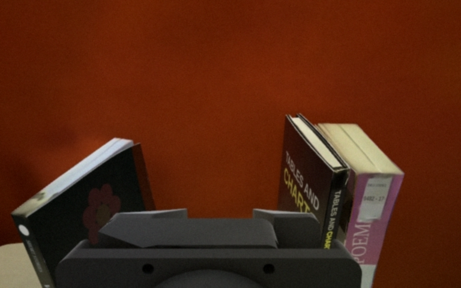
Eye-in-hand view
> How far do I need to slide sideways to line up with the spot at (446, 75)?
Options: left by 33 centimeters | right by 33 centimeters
right by 33 centimeters
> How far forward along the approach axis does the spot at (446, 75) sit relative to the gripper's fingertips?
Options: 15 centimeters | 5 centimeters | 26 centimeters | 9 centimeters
26 centimeters
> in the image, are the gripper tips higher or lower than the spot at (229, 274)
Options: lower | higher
higher
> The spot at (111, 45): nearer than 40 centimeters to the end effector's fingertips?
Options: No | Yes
Yes
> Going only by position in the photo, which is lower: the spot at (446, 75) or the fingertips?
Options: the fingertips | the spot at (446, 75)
the fingertips
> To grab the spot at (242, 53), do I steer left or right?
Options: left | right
right
